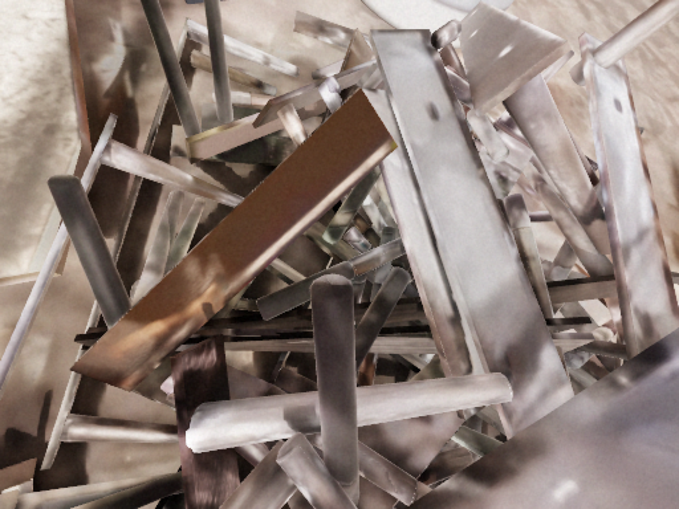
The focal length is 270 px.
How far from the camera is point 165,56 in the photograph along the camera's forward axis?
0.685ft

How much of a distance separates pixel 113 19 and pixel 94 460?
46.4 cm

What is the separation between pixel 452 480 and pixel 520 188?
0.457m

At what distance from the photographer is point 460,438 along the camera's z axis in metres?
0.203

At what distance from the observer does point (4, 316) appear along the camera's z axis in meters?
0.229

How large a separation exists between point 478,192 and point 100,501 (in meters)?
0.300

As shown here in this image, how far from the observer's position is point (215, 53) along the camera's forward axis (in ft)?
0.820

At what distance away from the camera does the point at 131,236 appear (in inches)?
10.45

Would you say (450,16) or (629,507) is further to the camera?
(450,16)

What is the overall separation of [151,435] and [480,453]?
24.1 cm

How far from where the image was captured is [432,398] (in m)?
0.127

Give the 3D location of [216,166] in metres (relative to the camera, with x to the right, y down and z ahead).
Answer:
(-0.141, -0.101, 0.313)

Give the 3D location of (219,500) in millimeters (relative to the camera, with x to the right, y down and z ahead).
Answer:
(-66, 136, 151)

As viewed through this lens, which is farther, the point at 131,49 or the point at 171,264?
the point at 131,49

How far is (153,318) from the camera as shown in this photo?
0.545 ft

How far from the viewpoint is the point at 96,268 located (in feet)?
0.456

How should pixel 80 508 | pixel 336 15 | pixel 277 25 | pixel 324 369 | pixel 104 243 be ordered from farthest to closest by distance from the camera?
pixel 336 15, pixel 277 25, pixel 80 508, pixel 104 243, pixel 324 369

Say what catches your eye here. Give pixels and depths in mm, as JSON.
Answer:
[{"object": "long flat bar", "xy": [516, 74], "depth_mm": 135}]
